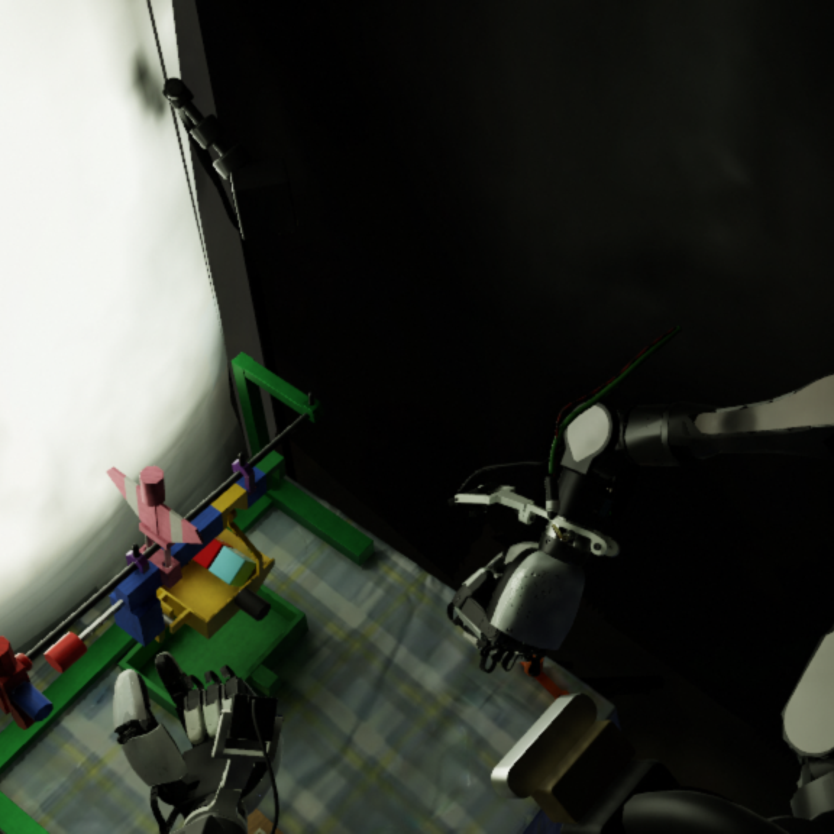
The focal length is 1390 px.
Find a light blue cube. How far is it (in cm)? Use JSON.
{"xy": [226, 561], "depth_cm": 135.7}
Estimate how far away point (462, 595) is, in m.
1.34
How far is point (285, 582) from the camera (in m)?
1.52
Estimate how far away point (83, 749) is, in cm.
140.2
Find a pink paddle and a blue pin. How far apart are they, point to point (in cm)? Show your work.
Pink paddle: at (148, 495), depth ≈ 117.3 cm
Blue pin: at (26, 695), depth ≈ 114.2 cm
Difference across the image ≈ 18.6 cm
Depth difference = 117.3 − 114.2 = 3.1 cm
Total distance = √(difference across the image² + depth difference²) = √(18.6² + 3.1²) = 18.9 cm
